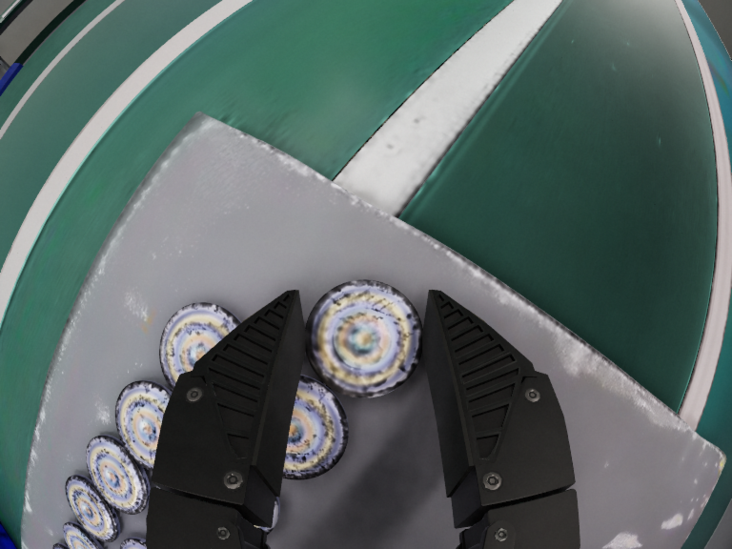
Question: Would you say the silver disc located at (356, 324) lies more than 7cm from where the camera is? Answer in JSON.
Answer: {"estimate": true}

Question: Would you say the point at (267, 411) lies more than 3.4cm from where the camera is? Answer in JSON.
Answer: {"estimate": true}

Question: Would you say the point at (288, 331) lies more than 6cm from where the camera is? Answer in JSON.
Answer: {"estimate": true}

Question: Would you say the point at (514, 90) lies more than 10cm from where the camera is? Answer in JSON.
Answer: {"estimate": true}

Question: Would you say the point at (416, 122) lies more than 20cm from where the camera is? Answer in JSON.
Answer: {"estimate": false}

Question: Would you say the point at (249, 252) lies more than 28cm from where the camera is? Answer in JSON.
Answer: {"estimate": false}

